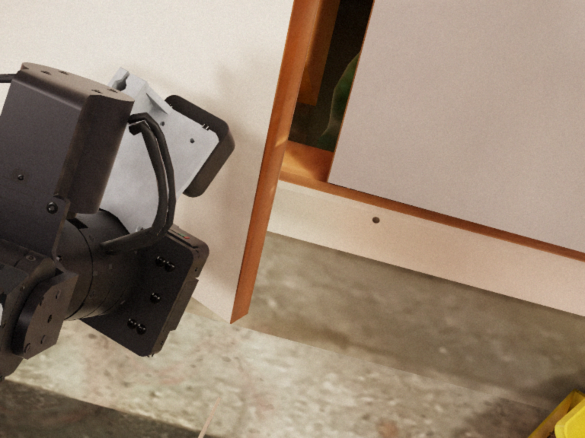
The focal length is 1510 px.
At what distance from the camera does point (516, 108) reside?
1.008 m

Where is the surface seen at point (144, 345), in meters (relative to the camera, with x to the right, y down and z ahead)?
(-0.079, 0.068, 0.808)

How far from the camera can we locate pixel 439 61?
3.267 ft

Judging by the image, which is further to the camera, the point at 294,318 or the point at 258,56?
the point at 294,318

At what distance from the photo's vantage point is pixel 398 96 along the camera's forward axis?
1.019m

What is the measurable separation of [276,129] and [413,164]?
0.229 meters

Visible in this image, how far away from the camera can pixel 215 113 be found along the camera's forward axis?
0.864 m

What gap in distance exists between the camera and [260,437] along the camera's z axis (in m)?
1.109

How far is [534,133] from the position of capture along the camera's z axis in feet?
3.340

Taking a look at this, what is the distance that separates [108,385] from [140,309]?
0.324 metres

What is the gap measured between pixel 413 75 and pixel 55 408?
1.164 feet

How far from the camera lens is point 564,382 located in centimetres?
116.3

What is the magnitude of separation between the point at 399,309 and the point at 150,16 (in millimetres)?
376

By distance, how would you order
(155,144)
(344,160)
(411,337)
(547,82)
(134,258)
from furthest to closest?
(411,337) → (344,160) → (547,82) → (134,258) → (155,144)

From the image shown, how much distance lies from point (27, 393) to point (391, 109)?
33.7 centimetres

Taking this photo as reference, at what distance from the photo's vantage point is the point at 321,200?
1085mm

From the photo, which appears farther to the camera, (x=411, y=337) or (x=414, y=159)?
(x=411, y=337)

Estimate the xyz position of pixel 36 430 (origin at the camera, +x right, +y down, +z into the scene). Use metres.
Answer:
(-0.182, 0.151, 1.075)

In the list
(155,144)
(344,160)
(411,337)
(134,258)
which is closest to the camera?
(155,144)

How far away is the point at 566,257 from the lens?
108.7 cm

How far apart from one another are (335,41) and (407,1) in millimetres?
368

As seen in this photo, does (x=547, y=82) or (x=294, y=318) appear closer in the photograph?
(x=547, y=82)

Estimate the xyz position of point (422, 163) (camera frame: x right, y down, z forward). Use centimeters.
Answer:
(9.0, -3.9, 105.0)
